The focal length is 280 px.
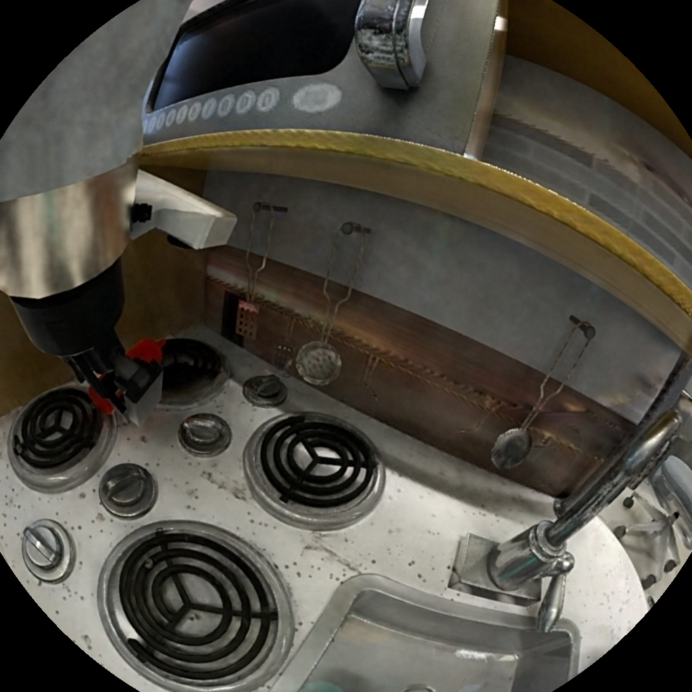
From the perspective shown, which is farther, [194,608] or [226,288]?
[226,288]

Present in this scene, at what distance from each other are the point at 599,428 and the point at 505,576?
192 millimetres

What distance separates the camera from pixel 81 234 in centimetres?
6.3

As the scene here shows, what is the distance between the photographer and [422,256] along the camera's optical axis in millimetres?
217

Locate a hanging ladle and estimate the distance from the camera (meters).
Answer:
(505, 452), 0.205 meters

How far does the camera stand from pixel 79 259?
6.8 centimetres

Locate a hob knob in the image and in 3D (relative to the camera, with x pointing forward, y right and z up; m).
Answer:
(263, 388), at (0.300, -0.092, -0.047)

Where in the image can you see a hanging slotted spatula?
(243, 304)

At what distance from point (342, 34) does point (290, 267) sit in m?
0.246

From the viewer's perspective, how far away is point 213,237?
148mm

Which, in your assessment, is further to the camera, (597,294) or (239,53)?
(597,294)

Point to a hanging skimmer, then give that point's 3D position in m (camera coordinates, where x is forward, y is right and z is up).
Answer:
[319, 359], at (0.259, -0.024, -0.013)

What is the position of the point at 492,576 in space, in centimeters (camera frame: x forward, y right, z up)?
(14.1, 11.4, -17.9)

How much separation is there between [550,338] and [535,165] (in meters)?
0.143

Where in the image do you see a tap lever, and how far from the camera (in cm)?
[561,570], 12.2 cm

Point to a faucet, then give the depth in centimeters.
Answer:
(627,467), 8.9 centimeters

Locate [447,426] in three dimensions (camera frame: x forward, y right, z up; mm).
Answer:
(285, 113, -89)

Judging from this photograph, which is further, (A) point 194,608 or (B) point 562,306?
(B) point 562,306

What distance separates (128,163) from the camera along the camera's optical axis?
0.219 feet

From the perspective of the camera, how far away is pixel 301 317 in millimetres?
320

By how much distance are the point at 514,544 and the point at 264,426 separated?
243 mm

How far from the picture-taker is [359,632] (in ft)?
0.489

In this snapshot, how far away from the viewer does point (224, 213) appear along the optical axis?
5.73 inches
